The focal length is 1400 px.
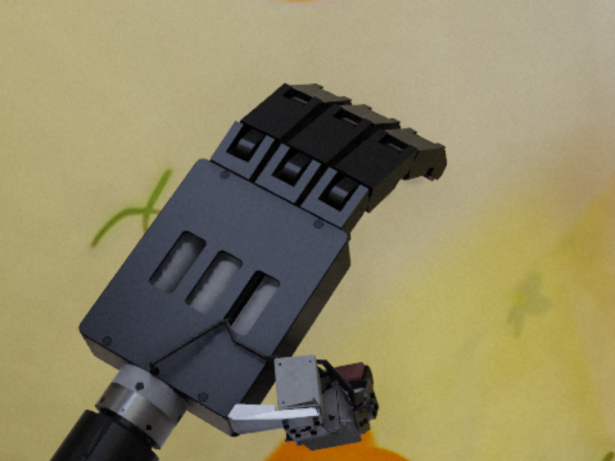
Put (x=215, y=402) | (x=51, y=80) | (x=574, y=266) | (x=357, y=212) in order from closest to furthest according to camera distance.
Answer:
(x=215, y=402) → (x=357, y=212) → (x=51, y=80) → (x=574, y=266)

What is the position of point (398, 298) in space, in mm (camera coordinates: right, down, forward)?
(71, 53, 1096)

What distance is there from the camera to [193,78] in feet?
3.271

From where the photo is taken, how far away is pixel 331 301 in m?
1.088

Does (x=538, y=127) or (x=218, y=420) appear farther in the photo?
(x=538, y=127)

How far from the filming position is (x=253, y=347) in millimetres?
793

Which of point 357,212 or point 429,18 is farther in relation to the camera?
point 429,18

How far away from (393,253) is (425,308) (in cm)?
5.8

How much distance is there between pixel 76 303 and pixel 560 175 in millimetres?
382

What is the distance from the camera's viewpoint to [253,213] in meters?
0.829

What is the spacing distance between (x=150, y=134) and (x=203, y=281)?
224 mm

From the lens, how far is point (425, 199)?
106.5 cm

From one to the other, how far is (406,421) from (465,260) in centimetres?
14.6

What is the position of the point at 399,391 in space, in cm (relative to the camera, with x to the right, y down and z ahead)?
(7.4, 12.9, 112.9)

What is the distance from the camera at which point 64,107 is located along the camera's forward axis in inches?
39.30

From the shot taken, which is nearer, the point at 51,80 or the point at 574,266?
the point at 51,80

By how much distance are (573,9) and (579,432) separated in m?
0.405

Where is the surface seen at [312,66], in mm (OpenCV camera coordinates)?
(4, -117, 1002)

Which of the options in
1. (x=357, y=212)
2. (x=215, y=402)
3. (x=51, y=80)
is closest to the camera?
(x=215, y=402)

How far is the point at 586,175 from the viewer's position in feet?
3.483

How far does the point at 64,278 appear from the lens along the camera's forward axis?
3.493 ft

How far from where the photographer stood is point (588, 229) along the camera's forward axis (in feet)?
3.575

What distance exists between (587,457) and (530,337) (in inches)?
6.19
